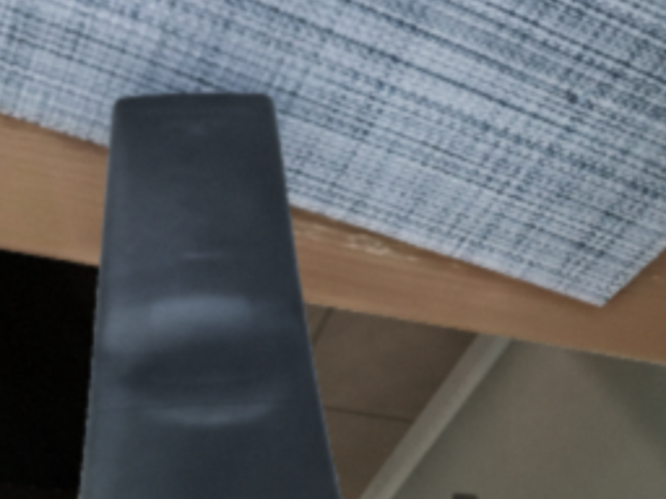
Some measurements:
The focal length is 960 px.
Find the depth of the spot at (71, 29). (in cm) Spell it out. Twenty-seven centimetres
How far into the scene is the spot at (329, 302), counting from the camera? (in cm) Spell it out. Thirty-seven centimetres
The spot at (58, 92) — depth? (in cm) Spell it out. Twenty-eight centimetres
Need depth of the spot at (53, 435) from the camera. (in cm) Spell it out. Forty-six centimetres
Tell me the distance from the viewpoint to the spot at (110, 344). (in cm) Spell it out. Nineteen centimetres
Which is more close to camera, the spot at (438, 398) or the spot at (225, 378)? The spot at (225, 378)
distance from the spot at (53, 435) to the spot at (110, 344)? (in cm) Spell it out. Twenty-nine centimetres
